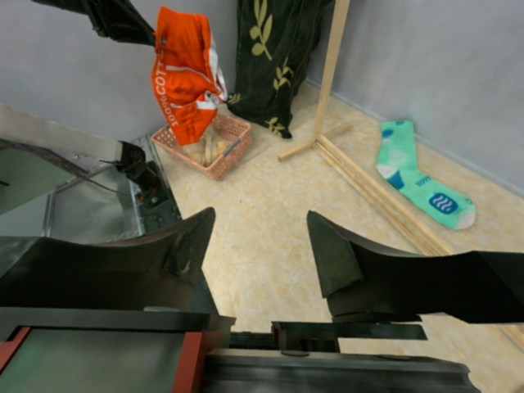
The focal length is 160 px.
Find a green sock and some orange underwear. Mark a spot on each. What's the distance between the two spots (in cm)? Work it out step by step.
Green sock: pixel (430, 201), depth ≈ 38.7 cm
Orange underwear: pixel (182, 41), depth ≈ 35.3 cm
Offset across the image ≈ 68.1 cm
Depth offset = 38.7 - 35.3 = 3.4 cm
Straight-line distance = sqrt(offset across the image^2 + depth offset^2) = sqrt(68.1^2 + 3.4^2) = 68.2 cm
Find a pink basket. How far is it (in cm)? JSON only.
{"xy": [215, 174], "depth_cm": 48.6}
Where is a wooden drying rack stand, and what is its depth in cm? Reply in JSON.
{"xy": [419, 237], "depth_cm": 34.1}
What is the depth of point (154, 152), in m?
0.650
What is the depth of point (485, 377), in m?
0.252
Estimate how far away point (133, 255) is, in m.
0.060
